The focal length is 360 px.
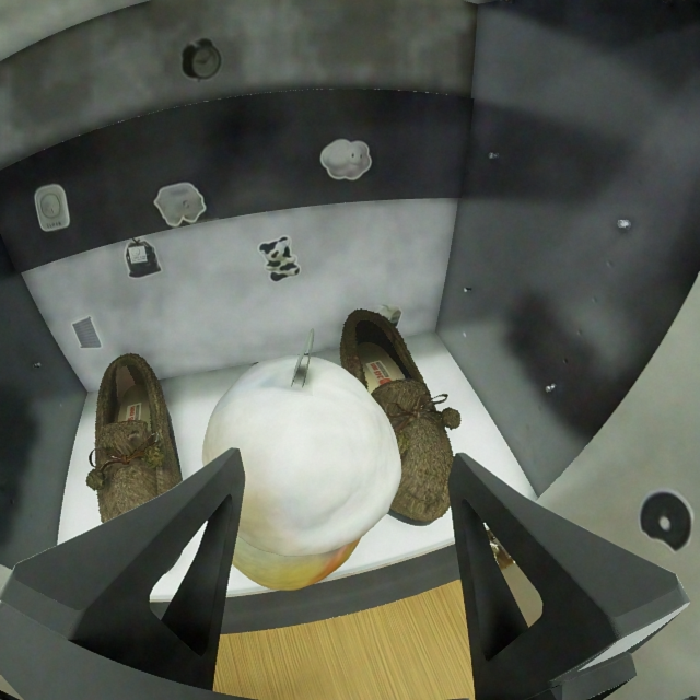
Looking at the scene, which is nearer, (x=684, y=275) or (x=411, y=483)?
(x=684, y=275)

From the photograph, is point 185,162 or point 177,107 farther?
point 185,162

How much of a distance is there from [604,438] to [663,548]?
0.091 meters

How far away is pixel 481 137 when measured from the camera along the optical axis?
0.295 meters

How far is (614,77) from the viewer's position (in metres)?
0.135

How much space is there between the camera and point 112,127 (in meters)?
0.218

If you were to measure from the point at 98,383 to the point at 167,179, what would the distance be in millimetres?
295

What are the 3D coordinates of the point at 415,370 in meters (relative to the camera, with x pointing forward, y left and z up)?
(0.364, -0.067, -0.021)

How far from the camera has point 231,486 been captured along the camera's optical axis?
93 mm

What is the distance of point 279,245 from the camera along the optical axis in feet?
1.163

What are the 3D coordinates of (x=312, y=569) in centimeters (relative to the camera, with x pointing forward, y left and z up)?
(19.2, 2.3, -13.7)

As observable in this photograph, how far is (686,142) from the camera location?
109 mm

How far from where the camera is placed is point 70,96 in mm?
186

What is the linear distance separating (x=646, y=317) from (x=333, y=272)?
31.3cm

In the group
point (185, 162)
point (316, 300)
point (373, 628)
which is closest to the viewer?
point (185, 162)

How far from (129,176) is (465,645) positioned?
2.542ft

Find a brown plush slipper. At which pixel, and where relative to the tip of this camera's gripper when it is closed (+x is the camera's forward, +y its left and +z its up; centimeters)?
[150,468], offset (16.0, 17.4, -6.7)

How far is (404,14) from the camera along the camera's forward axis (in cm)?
21.9
